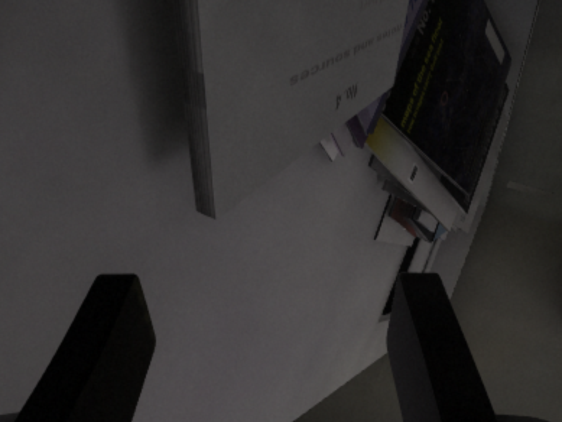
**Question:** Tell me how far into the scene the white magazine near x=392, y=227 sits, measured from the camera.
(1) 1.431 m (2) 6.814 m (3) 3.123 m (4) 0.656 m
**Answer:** 4

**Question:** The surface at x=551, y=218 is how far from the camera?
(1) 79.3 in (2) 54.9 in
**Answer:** 2

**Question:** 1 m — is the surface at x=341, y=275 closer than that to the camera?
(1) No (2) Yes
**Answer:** 2

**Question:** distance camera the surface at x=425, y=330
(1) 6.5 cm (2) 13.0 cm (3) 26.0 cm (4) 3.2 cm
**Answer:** 1

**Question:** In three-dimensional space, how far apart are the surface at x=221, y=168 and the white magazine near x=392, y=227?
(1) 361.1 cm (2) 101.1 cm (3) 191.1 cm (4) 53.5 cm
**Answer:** 4

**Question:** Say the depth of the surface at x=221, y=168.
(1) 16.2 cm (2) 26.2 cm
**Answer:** 1

